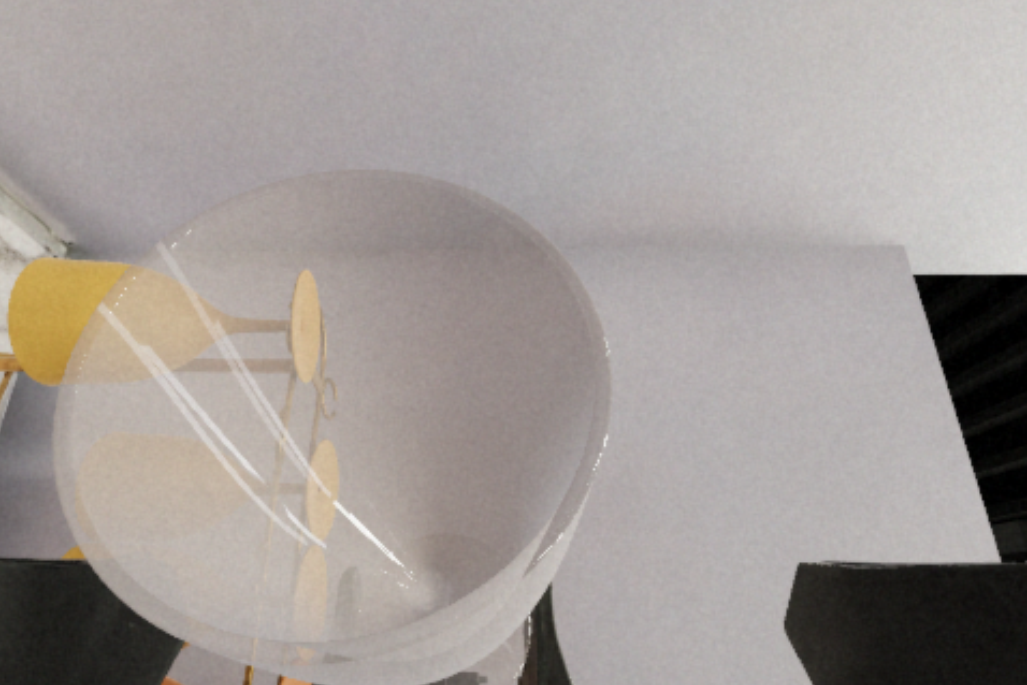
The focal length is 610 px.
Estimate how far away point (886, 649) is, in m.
0.062
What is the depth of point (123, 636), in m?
0.070
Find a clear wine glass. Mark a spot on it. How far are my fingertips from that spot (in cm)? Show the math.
Where the fingertips would meet: pixel (496, 552), depth: about 7.7 cm
Clear wine glass: pixel (359, 509), depth: about 14.3 cm
Forward = object depth - fingertip depth = 14.3 - 7.7 = 6.6 cm
Right of the fingertips: about -3.0 cm
Down from the fingertips: about 1.0 cm
Straight-line distance = sqrt(forward^2 + right^2 + down^2) = sqrt(6.6^2 + (-3.0)^2 + 1.0^2) = 7.3 cm
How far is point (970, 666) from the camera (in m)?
0.052
